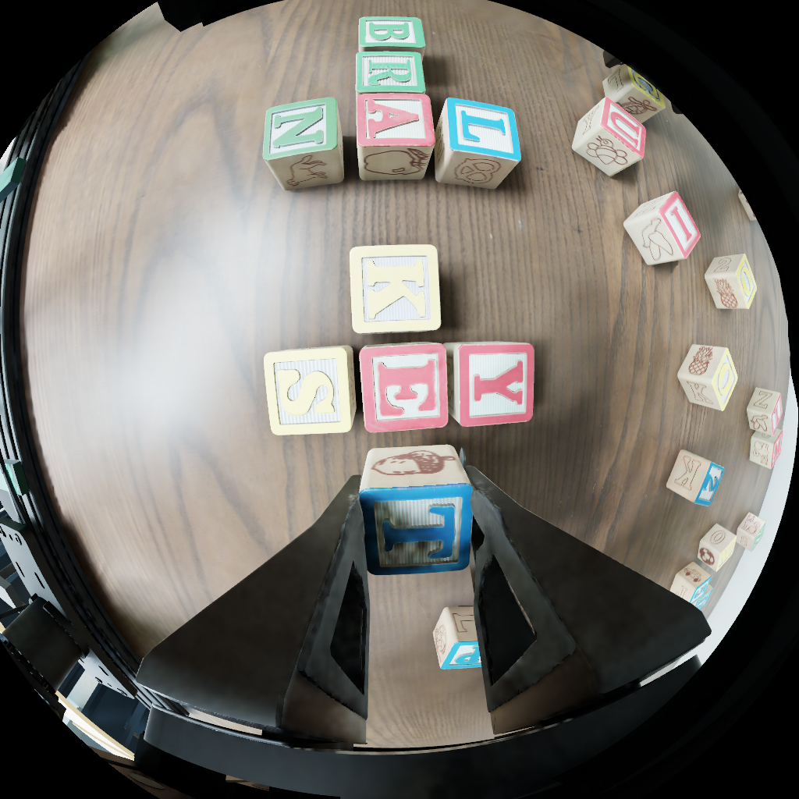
Would you say the block located at (321, 392) is left or right of the gripper? Tell me briefly. I'm going with left.
Give the vertical distance between the gripper's pointing direction and the block located at (321, 392) in the hand-mounted camera view. Tell me briefly. Target offset 2.2 cm up.
